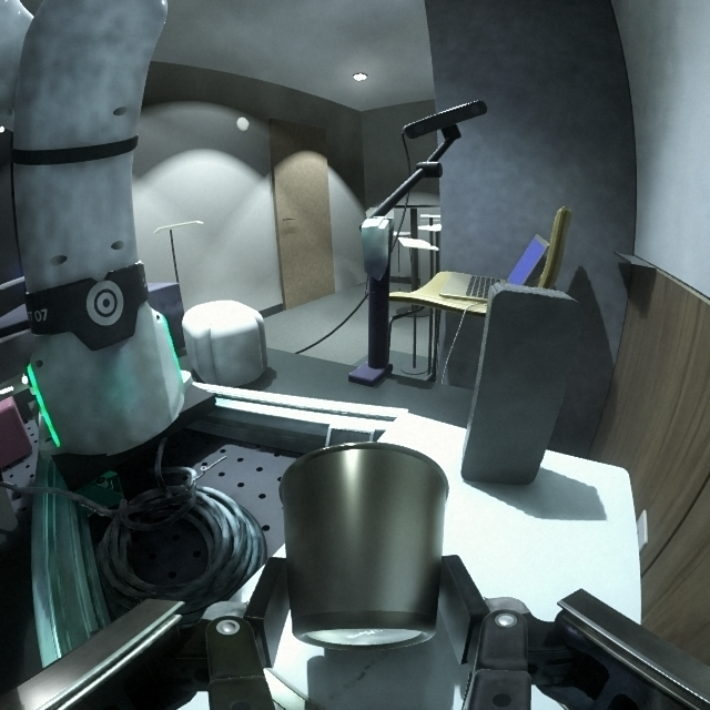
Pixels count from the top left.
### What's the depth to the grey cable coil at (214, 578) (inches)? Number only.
6.8

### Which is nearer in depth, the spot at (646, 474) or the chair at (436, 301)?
spot at (646, 474)

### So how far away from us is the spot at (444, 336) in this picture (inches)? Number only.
57.1

